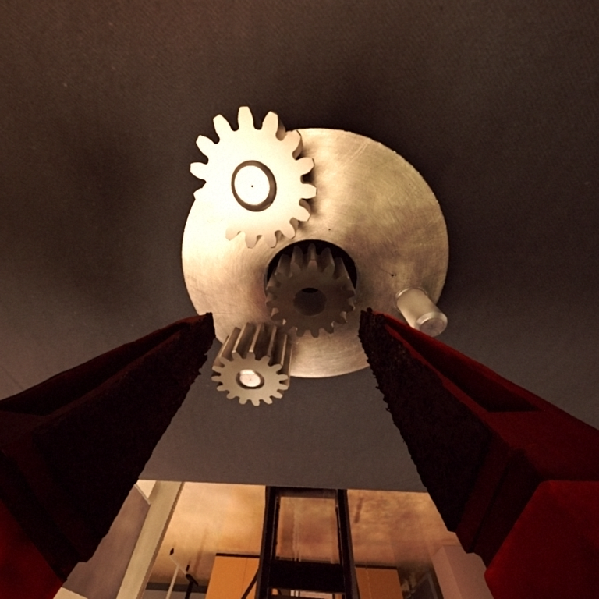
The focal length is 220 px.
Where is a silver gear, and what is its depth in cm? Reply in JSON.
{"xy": [217, 176], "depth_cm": 7.4}
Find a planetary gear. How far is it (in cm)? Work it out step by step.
Pixel: (332, 281)
Edge pixels: (266, 287), (355, 292)
Size in pixels = √((355 - 266)² + (292 - 287)²) = 89 px
True size ≈ 4.1 cm
Depth = focal length · true size / size in pixels = 220 · 4.1 / 89 = 10.1 cm
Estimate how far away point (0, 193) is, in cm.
11.1
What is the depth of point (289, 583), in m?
0.373
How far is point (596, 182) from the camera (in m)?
0.099
